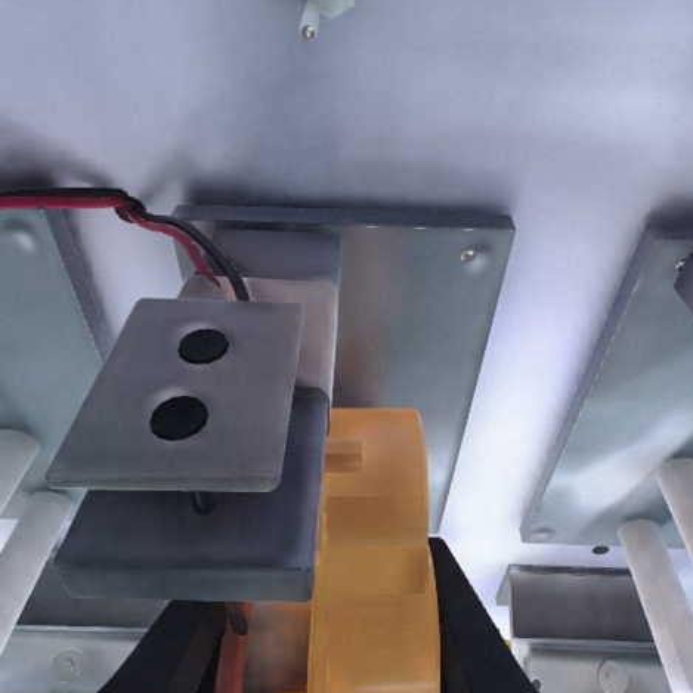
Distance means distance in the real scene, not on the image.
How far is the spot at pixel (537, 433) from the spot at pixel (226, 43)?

130 millimeters

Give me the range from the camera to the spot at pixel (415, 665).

79 millimeters

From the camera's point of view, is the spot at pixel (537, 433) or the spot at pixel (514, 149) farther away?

the spot at pixel (537, 433)

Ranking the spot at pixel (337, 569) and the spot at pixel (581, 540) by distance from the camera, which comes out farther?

the spot at pixel (581, 540)

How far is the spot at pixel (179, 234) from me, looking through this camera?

104 millimeters

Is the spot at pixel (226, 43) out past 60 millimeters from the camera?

yes

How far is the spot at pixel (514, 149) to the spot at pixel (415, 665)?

93 millimeters

